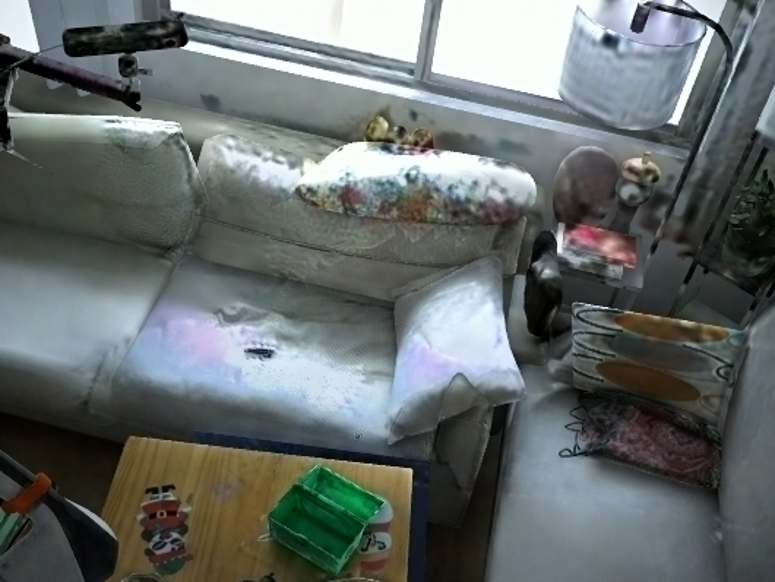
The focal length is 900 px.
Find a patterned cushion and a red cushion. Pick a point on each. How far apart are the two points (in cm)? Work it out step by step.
Patterned cushion: pixel (641, 357), depth ≈ 244.1 cm
Red cushion: pixel (641, 433), depth ≈ 234.3 cm
Difference in the image plane ≈ 19.3 cm
Depth difference = 244.1 - 234.3 = 9.8 cm
Total distance = √(difference in the image plane² + depth difference²) = √(19.3² + 9.8²) = 21.6 cm
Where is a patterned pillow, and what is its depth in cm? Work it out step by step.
Location: (334, 183)
Edge pixels: (307, 172), (535, 199)
Span in pixels = √((535 - 307)² + (199 - 172)²) = 230 px
Real span ≈ 66.5 cm
Distance = focal length · real span / span in pixels = 900 · 66.5 / 230 = 260.2 cm
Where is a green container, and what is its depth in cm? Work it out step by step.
Location: (335, 527)
Edge pixels: (299, 554), (345, 479)
Span in pixels = √((345 - 299)² + (554 - 479)²) = 88 px
Real span ≈ 14.8 cm
Distance = focal length · real span / span in pixels = 900 · 14.8 / 88 = 151.4 cm
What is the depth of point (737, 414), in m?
2.327
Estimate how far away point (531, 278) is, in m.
2.603
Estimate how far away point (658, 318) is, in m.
2.452
